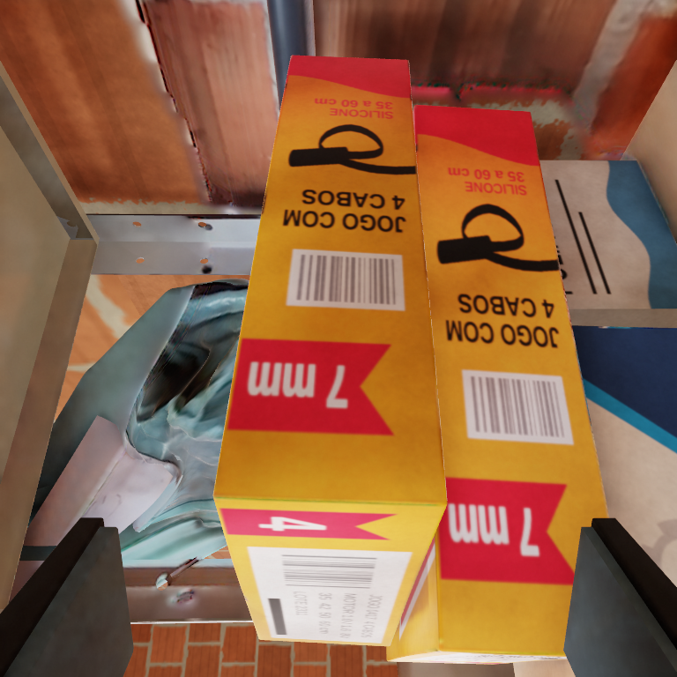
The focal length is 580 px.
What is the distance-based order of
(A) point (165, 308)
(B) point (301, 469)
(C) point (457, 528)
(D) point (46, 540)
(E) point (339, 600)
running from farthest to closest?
(A) point (165, 308), (D) point (46, 540), (E) point (339, 600), (C) point (457, 528), (B) point (301, 469)

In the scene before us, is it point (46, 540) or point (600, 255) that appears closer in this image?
point (600, 255)

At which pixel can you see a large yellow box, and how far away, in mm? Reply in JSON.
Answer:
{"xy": [370, 502], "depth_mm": 132}

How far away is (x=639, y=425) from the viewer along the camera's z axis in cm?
20.8

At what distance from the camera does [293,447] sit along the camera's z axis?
0.140 m

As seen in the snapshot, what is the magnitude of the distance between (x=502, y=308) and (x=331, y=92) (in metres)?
0.119

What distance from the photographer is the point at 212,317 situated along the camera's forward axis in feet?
1.400

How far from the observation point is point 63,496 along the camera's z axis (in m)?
0.370

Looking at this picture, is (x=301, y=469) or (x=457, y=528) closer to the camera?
(x=301, y=469)

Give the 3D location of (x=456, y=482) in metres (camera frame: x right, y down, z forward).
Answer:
(0.035, 0.043, 0.173)

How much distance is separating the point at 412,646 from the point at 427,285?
0.403ft

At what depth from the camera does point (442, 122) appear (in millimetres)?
255

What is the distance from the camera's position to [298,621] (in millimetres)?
211

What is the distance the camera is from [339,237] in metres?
0.187

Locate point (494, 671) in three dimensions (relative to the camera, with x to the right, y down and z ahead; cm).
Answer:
(8.6, 18.3, 32.0)

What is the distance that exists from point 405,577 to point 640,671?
0.306 feet

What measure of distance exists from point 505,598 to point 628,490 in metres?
0.066

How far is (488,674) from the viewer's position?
31.9cm
